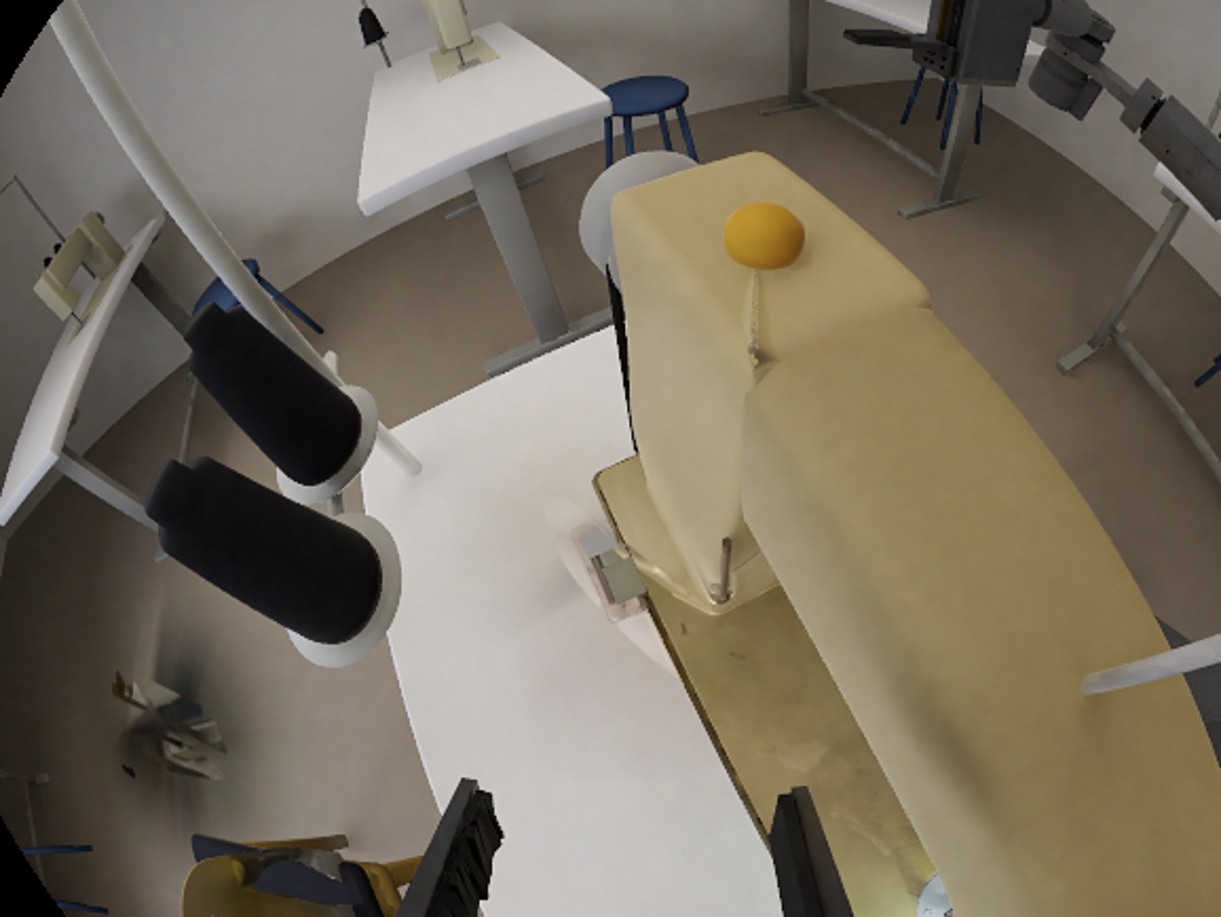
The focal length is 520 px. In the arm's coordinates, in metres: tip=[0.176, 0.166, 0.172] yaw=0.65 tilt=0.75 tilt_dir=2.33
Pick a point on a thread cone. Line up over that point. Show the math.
Thread cone: at (252, 537)
Spot straight below the gripper: (691, 756)
Offset right in the image ≈ -0.151 m
Offset up in the image ≈ 0.074 m
Image right, in the arm's axes = (cos(yaw), sin(yaw)) = (cos(0.65), sin(0.65)) = (0.796, 0.605)
Image up, in the arm's axes = (-sin(yaw), cos(yaw)) = (-0.605, 0.796)
Move = offset right · image right + offset up · image up = -0.151 · (0.796, 0.605) + 0.074 · (-0.605, 0.796) = (-0.165, -0.032) m
Goal = tip + move = (0.176, 0.166) + (-0.165, -0.032) = (0.011, 0.134) m
Length of the move = √((-0.165)² + (-0.032)²) = 0.168 m
Already lined up (within 0.02 m)? 0.168 ≥ 0.02, so no
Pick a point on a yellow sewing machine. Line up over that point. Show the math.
Yellow sewing machine: at (812, 370)
Spot straight below the gripper: (691, 756)
Offset right in the image ≈ 0.050 m
Offset up in the image ≈ 0.112 m
Image right, in the arm's axes = (cos(yaw), sin(yaw)) = (cos(0.65), sin(0.65)) = (0.796, 0.605)
Image up, in the arm's axes = (-sin(yaw), cos(yaw)) = (-0.605, 0.796)
Move = offset right · image right + offset up · image up = 0.050 · (0.796, 0.605) + 0.112 · (-0.605, 0.796) = (-0.028, 0.119) m
Goal = tip + move = (0.176, 0.166) + (-0.028, 0.119) = (0.148, 0.285) m
Length of the move = √((-0.028)² + 0.119²) = 0.122 m
Already lined up (within 0.02 m)? 0.122 ≥ 0.02, so no
